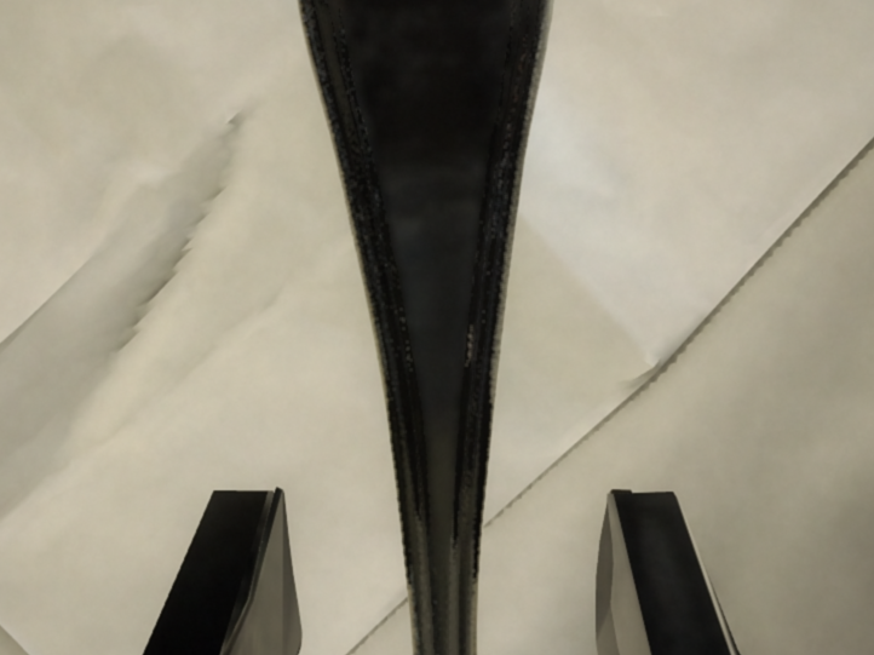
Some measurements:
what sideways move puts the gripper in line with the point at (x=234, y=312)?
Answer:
left by 3.7 centimetres
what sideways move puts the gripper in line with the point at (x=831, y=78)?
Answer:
right by 6.7 centimetres
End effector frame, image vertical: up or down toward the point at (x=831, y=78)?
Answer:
up
